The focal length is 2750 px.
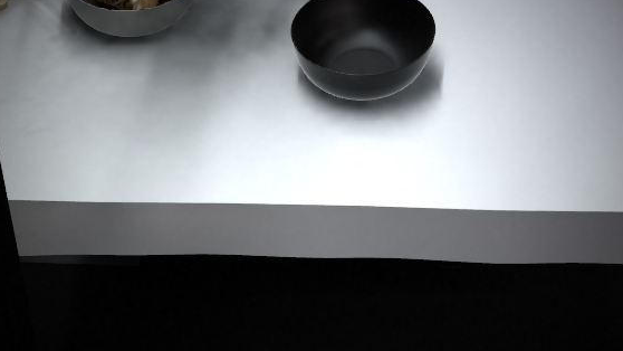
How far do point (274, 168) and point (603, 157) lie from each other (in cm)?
37.6

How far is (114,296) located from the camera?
159.89 inches

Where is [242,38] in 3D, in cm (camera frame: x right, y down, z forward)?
(-8.3, -16.5, 331.7)

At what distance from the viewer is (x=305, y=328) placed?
13.129 ft

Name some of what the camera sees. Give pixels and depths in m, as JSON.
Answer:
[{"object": "black dish", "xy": [362, 21], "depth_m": 3.301}]

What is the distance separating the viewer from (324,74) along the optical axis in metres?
3.173

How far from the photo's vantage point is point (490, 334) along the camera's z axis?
3.982 meters

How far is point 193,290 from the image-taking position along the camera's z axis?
13.346 ft

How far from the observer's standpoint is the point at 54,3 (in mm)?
3378

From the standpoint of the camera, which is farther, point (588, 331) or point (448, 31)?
point (588, 331)

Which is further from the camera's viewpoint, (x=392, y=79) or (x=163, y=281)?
(x=163, y=281)

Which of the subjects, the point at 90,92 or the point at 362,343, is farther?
the point at 362,343

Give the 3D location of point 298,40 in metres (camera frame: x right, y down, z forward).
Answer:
(-0.015, -0.159, 3.252)

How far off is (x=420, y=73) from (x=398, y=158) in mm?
156

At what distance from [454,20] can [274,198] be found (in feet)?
1.260

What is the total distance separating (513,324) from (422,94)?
0.844 metres

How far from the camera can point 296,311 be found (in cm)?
402.9

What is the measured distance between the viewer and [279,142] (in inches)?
124.81
